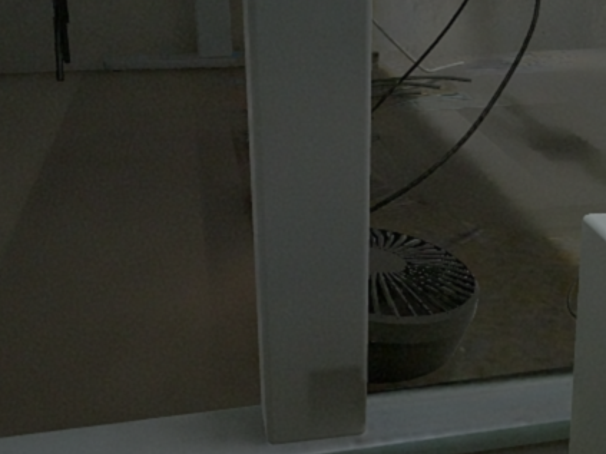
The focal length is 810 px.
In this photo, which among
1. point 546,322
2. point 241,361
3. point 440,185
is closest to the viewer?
point 241,361

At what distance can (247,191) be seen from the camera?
121.5 centimetres

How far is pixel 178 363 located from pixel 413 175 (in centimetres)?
58.9

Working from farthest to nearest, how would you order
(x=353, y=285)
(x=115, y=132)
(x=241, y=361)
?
(x=115, y=132)
(x=241, y=361)
(x=353, y=285)

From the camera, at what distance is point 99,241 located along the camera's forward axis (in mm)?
1063

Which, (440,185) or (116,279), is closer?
(116,279)

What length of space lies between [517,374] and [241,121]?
0.95 metres

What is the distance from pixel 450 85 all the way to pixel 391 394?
3.925 ft

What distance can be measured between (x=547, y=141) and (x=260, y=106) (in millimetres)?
997

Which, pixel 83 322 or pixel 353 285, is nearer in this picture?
pixel 353 285

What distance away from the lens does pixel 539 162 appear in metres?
1.31

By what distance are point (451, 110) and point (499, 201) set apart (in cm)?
46.7

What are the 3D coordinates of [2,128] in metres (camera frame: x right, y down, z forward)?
(-0.570, -0.187, 1.533)

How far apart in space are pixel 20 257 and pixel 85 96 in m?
0.79

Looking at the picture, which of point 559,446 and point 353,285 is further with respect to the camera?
point 559,446

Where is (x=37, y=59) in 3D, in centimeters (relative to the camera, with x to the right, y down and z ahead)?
(-63.7, -40.3, 194.1)

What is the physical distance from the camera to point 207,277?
3.165 feet

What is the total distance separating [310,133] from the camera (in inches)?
21.09

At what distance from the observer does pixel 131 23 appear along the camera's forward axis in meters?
1.93

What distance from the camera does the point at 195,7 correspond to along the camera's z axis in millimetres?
1871

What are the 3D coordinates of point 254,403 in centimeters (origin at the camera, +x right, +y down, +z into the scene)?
(-4.4, 16.0, 73.9)

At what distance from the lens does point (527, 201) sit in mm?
1159

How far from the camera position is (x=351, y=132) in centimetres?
54.0
